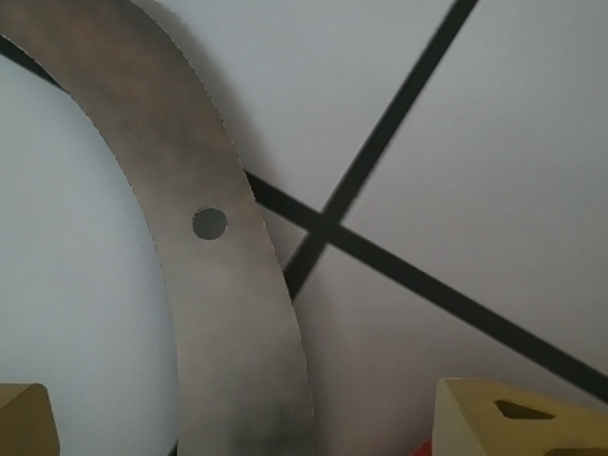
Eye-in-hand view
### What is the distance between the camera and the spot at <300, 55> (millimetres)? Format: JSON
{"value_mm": 136}

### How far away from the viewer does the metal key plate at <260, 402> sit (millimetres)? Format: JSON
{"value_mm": 112}

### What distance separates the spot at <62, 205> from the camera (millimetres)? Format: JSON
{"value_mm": 129}

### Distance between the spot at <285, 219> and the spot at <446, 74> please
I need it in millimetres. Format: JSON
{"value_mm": 42}

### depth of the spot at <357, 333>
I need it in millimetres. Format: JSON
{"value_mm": 120}

